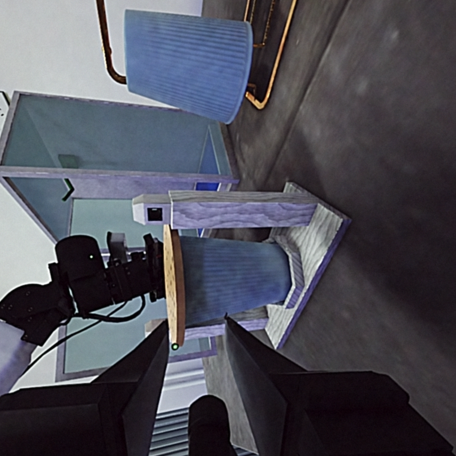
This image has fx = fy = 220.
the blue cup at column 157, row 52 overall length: 0.11 m.
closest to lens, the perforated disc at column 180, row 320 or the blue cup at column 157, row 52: The perforated disc.
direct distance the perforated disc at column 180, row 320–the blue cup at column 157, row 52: 0.22 m.
